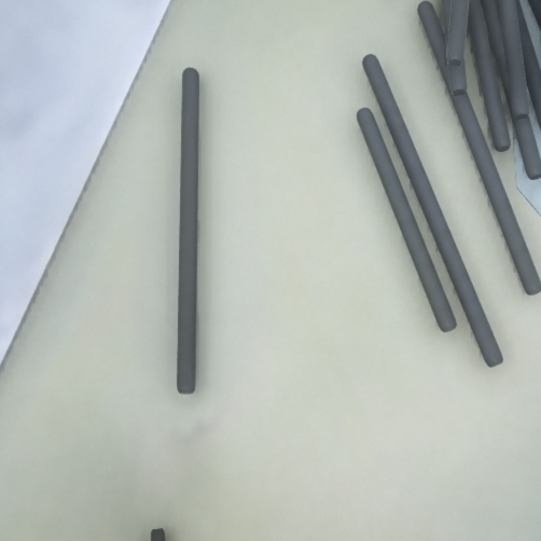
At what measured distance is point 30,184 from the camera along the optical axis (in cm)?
16.7

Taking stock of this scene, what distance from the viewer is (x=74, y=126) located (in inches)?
6.67

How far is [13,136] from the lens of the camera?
6.73 inches

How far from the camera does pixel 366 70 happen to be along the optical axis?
0.530ft

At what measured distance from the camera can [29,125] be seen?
0.562ft

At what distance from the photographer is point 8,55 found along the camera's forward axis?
178 millimetres

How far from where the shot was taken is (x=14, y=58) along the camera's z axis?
0.581ft

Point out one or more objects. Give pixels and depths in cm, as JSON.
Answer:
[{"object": "thin dark grey rod", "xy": [190, 184], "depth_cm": 15.9}]

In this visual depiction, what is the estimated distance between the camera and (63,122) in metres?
0.170
